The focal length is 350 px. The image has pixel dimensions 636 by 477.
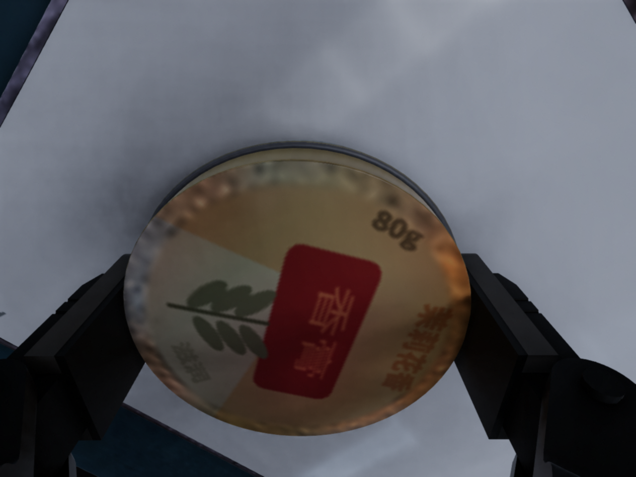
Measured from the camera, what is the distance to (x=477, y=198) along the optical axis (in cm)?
11.3

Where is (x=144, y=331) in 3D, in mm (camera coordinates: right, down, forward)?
(-38, 21, 78)

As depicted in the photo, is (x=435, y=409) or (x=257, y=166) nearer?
(x=257, y=166)

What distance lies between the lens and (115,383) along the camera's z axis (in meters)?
0.072

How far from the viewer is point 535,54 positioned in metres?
0.095

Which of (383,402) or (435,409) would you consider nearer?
(383,402)

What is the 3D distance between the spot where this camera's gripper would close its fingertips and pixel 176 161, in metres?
0.052

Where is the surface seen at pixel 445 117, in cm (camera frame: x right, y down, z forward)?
(3.7, -3.5, 10.2)

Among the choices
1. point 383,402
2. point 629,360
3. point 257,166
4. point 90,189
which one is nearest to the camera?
point 257,166

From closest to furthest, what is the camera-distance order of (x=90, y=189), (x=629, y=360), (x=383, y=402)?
(x=383, y=402) → (x=90, y=189) → (x=629, y=360)

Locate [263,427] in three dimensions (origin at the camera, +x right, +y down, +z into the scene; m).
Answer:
(-0.014, 0.050, 0.093)

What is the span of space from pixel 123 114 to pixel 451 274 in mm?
97

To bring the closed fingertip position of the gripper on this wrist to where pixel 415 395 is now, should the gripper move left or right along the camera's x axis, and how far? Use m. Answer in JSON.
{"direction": "right", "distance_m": 0.029}

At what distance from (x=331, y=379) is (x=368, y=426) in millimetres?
95

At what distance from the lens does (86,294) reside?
7.3 centimetres

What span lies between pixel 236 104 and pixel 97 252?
0.070 meters

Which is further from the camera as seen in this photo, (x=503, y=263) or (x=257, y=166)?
(x=503, y=263)

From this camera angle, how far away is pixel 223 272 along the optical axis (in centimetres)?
7.1

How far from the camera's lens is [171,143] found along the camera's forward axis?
10.4cm

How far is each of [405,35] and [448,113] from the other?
0.080ft

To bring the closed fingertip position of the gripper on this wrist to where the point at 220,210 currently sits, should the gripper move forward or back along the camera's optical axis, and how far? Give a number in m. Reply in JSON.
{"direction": "back", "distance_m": 0.033}

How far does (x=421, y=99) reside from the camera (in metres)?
0.100

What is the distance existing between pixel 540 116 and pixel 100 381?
12.8cm

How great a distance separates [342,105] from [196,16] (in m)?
0.044

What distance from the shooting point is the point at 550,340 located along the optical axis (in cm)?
6.7

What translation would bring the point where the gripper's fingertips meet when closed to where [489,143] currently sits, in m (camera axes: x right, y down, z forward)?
(0.056, -0.039, 0.008)

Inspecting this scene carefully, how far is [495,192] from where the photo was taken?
0.368 feet
